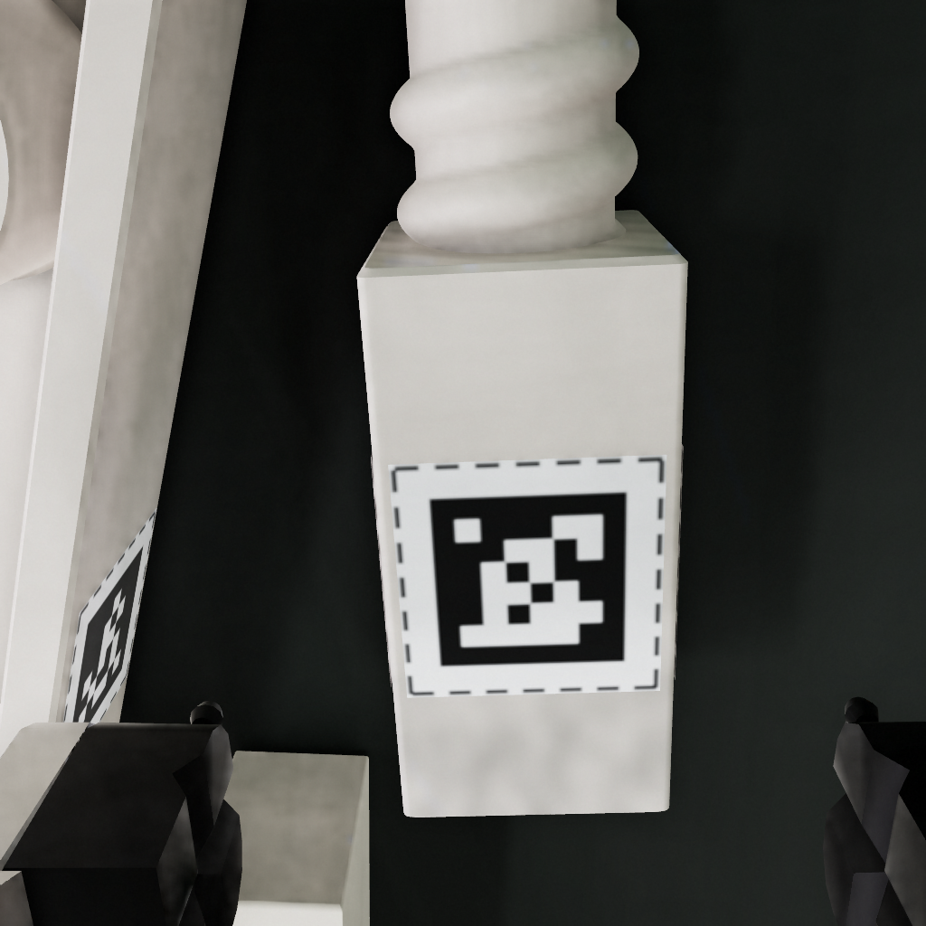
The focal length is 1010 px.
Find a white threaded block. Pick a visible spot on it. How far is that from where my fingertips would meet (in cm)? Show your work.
Where the fingertips would meet: pixel (531, 788), depth ≈ 8.1 cm
White threaded block: pixel (510, 203), depth ≈ 9.2 cm
Forward = object depth - fingertip depth = 9.2 - 8.1 = 1.1 cm
Right of the fingertips ≈ -0.1 cm
Down from the fingertips ≈ -4.9 cm
Total distance = sqrt(forward^2 + right^2 + down^2) = sqrt(1.1^2 + (-0.1)^2 + (-4.9)^2) = 5.0 cm
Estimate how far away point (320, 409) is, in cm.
12.9
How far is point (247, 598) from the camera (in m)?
0.139
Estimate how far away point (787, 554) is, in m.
0.135
